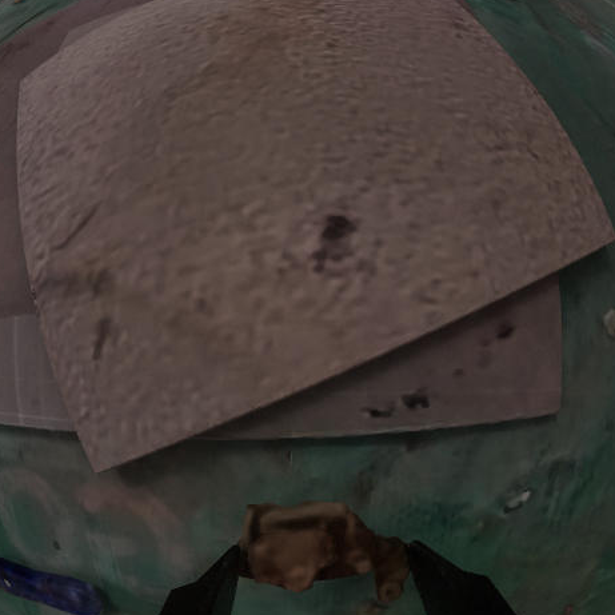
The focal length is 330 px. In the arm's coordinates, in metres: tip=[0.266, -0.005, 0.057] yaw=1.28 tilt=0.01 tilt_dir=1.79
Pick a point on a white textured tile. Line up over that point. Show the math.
White textured tile: at (204, 270)
Where the gripper would land: (319, 501)
Offset right in the image ≈ -0.045 m
Offset up in the image ≈ 0.099 m
Image right, in the arm's axes = (cos(yaw), sin(yaw)) = (cos(1.28), sin(1.28)) = (0.287, 0.958)
Image up, in the arm's axes = (-sin(yaw), cos(yaw)) = (-0.958, 0.287)
Move = offset right * image right + offset up * image up = -0.045 * (0.287, 0.958) + 0.099 * (-0.958, 0.287) = (-0.108, -0.015) m
Target = tip + move = (0.266, -0.005) + (-0.108, -0.015) = (0.158, -0.020) m
Distance to move = sqrt((-0.108)^2 + (-0.015)^2) = 0.109 m
Lined up to begin with (within 0.02 m)? 0.109 >= 0.02, so no
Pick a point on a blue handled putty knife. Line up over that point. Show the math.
Blue handled putty knife: at (52, 590)
Where the gripper would land: (319, 501)
Offset right in the image ≈ -0.161 m
Offset up in the image ≈ -0.079 m
Image right, in the arm's axes = (cos(yaw), sin(yaw)) = (cos(1.28), sin(1.28)) = (0.287, 0.958)
Image up, in the arm's axes = (-sin(yaw), cos(yaw)) = (-0.958, 0.287)
Move = offset right * image right + offset up * image up = -0.161 * (0.287, 0.958) + (-0.079) * (-0.958, 0.287) = (0.029, -0.177) m
Target = tip + move = (0.266, -0.005) + (0.029, -0.177) = (0.295, -0.182) m
Distance to move = sqrt(0.029^2 + (-0.177)^2) = 0.179 m
Lined up to begin with (within 0.02 m)? 0.179 >= 0.02, so no
